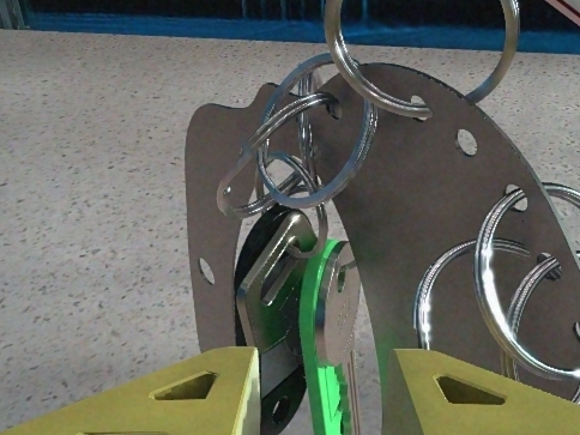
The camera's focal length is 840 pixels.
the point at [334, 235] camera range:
43.8 cm
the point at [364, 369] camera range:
35.4 cm
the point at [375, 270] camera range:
14.0 cm
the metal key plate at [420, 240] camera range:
12.6 cm
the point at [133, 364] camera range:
36.7 cm
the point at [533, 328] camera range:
11.4 cm
